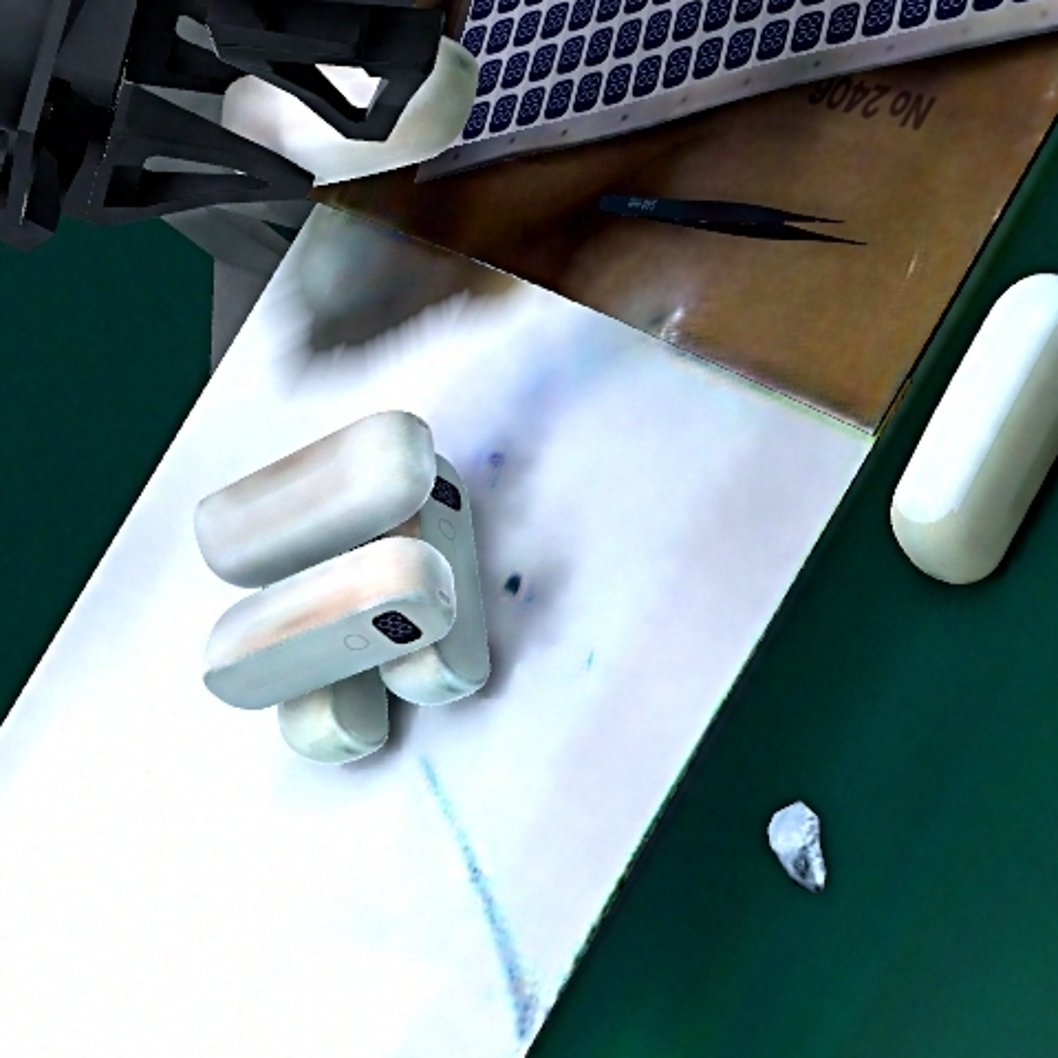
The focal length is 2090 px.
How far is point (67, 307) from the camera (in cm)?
248.0
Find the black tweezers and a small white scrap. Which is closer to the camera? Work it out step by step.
Black tweezers: at (730, 221), depth ≈ 81.2 cm
Small white scrap: at (805, 871), depth ≈ 69.1 cm
Depths: 69.1 < 81.2
Closer: small white scrap
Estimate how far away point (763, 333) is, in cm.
79.6
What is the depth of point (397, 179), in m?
0.960
